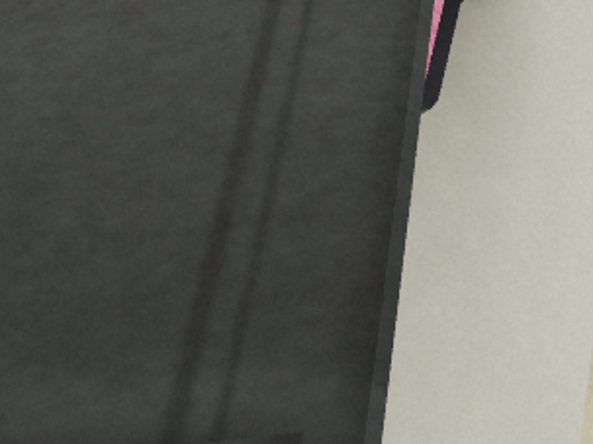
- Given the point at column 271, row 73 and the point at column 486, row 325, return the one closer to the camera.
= point at column 271, row 73
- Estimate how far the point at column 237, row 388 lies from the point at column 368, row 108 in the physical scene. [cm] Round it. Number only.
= 4
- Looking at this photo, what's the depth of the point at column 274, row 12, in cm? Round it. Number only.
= 17
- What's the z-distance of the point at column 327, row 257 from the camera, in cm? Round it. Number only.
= 15
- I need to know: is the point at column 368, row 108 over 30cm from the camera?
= no
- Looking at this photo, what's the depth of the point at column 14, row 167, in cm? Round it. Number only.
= 16
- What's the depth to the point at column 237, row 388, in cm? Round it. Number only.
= 14
